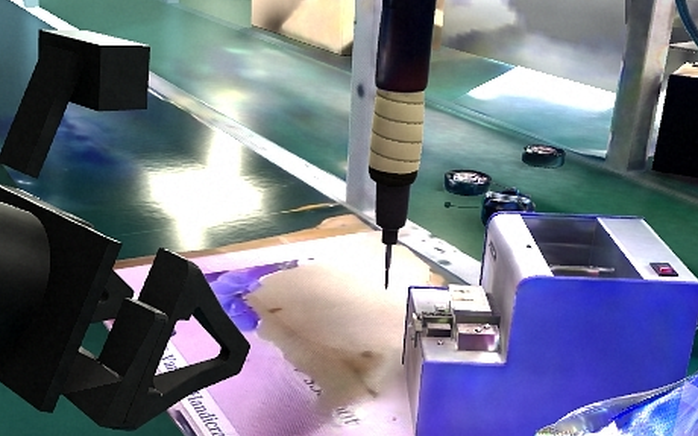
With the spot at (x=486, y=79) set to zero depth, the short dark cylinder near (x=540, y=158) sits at -0.63 meters.
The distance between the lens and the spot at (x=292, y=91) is 1.85 meters.
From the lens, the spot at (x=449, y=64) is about 2.20 meters away.
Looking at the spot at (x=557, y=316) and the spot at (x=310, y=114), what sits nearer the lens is the spot at (x=557, y=316).
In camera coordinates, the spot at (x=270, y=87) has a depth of 1.88 meters.
